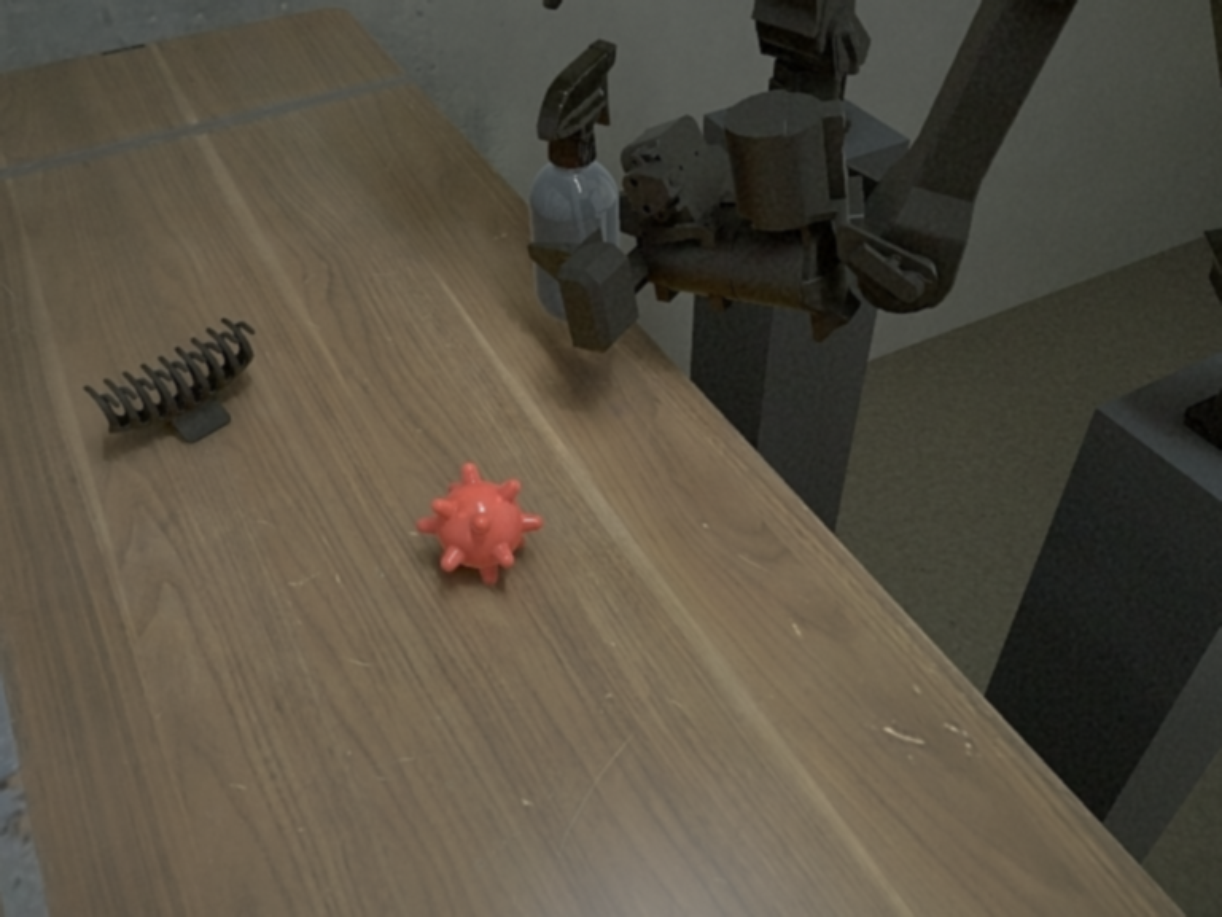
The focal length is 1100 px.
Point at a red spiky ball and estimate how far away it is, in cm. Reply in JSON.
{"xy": [484, 524], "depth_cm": 60.5}
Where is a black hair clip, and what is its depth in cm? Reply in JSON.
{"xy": [185, 414], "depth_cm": 73.8}
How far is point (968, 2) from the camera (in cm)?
174.0
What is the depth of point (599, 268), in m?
0.67
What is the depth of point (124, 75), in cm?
114.5
